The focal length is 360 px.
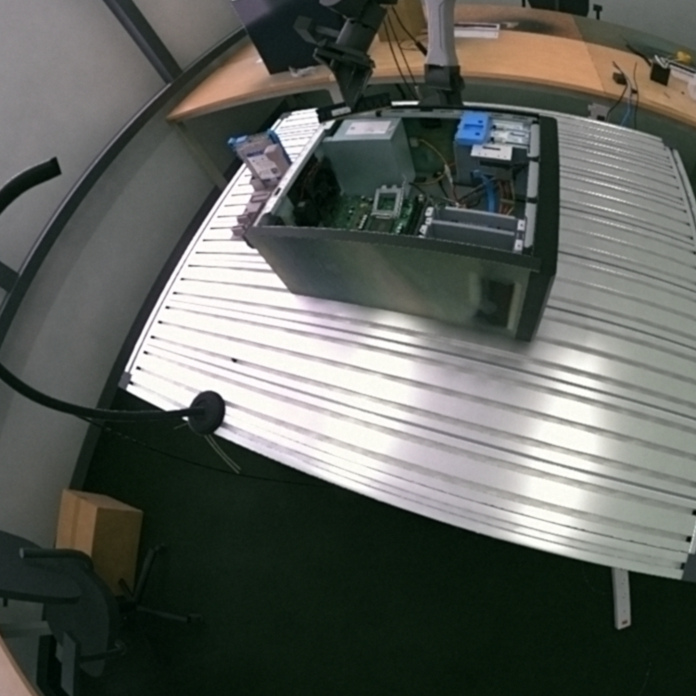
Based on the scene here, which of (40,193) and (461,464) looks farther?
(40,193)

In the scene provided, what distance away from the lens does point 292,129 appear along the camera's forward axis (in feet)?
3.20

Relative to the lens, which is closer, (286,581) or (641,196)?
(641,196)

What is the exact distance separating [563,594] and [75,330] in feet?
8.21

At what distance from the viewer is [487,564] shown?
1034 millimetres

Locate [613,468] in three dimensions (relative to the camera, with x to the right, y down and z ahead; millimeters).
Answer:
(372, 158, 393)

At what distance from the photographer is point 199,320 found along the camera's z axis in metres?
0.73

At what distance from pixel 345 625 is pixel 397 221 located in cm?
131.8

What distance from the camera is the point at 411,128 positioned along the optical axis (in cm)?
61.8

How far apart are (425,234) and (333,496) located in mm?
1107

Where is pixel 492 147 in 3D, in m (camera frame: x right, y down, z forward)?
(0.227, -0.318, 0.484)

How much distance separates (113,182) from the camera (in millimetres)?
1562

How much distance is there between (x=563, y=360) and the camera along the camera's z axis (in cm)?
47.9

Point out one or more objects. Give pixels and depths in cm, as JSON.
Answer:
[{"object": "memory module", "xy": [323, 118], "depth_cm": 56.1}, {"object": "power strip", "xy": [617, 578], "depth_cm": 83.2}]

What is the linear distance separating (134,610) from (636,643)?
2098 millimetres

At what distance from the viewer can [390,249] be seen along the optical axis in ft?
1.45

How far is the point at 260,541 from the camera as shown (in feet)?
4.21

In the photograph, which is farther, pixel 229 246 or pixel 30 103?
pixel 30 103
